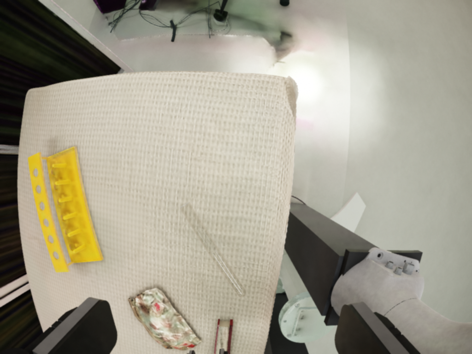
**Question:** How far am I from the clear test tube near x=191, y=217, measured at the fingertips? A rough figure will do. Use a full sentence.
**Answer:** Measured from the fingertips, the clear test tube near x=191, y=217 is 31cm away.

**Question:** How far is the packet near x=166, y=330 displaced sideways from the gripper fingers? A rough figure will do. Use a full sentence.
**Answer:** In the left-right direction, the packet near x=166, y=330 is displaced from the claw by 13cm to the left.

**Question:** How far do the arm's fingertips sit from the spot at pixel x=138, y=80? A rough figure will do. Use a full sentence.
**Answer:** The gap from the gripper tips to the spot at pixel x=138, y=80 is around 43cm.

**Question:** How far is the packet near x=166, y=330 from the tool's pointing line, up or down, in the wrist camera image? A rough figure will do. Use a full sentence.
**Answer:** To line the gripper up with the packet near x=166, y=330 in its own frame, it must move 27cm down.

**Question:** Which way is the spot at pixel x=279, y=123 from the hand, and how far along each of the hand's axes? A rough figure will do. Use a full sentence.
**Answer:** In the end effector's own frame, reaching the spot at pixel x=279, y=123 takes a move of 8cm to the right, 13cm up and 32cm forward.

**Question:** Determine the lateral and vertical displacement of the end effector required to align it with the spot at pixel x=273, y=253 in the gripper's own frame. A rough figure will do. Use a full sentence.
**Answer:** The sideways and vertical offset from the gripper's axis to the spot at pixel x=273, y=253 is 7cm to the right and 10cm down.

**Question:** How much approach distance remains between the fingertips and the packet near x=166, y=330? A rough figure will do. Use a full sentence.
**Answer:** To be level with the packet near x=166, y=330, the gripper must still advance 29cm.

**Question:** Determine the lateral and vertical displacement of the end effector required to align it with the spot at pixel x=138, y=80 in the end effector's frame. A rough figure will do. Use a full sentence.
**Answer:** In gripper coordinates, pointing the fingers straight at the spot at pixel x=138, y=80 calls for a shift of 18cm to the left and 21cm up.

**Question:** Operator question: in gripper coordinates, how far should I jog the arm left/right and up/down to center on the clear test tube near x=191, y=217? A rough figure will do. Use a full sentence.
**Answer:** To center the clear test tube near x=191, y=217 on the tool axis, the gripper moves 7cm to the left and 3cm down.

